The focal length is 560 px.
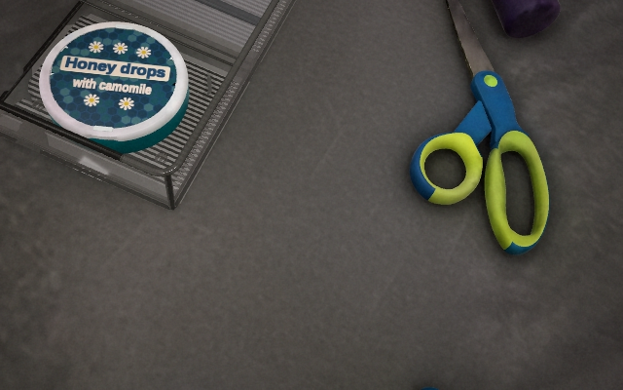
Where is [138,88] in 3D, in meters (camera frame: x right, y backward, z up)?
(-0.095, -0.306, 0.058)

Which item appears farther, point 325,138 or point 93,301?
point 325,138

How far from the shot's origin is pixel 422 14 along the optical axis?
392 mm

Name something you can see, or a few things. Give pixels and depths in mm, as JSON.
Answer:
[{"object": "teal round mint box", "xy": [113, 80], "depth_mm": 305}]

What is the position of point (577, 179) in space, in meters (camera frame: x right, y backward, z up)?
(0.168, -0.352, 0.009)

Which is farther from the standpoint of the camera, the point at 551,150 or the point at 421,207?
the point at 551,150

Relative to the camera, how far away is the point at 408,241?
318 mm

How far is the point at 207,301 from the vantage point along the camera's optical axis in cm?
28.7

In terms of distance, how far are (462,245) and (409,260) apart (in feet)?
0.113

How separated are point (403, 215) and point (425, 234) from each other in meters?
0.017

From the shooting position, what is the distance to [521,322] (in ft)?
1.009

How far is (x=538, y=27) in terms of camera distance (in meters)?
0.387

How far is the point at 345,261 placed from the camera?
0.307 metres

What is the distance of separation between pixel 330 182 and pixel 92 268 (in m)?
0.137

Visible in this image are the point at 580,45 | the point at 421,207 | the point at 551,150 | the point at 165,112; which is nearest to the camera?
the point at 165,112

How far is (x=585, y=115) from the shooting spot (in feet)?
1.226

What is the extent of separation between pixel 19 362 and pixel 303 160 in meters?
0.178

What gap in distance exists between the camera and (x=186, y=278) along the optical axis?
0.290 m
